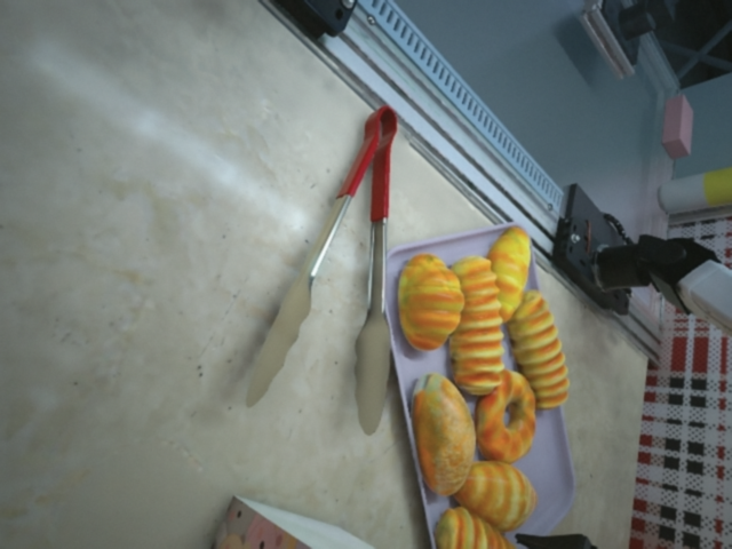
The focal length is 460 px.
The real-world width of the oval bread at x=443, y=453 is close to 5.9 cm.
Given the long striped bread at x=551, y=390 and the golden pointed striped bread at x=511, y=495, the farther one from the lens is the long striped bread.
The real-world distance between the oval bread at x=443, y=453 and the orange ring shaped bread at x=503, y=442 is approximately 12.0 cm.
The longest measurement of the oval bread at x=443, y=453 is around 11.2 cm.
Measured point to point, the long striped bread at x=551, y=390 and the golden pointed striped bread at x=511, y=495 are 13.9 cm apart.
